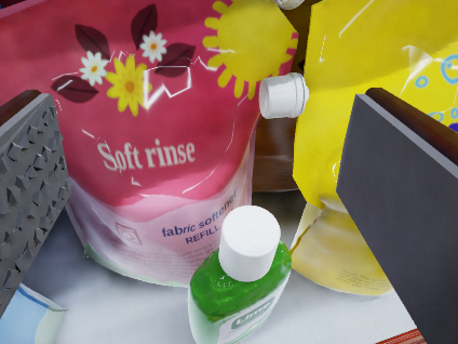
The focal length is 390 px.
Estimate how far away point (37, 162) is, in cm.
7.4
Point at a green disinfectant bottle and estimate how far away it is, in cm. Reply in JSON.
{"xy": [243, 302], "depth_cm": 22.6}
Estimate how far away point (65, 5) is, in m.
0.19
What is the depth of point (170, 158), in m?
0.23
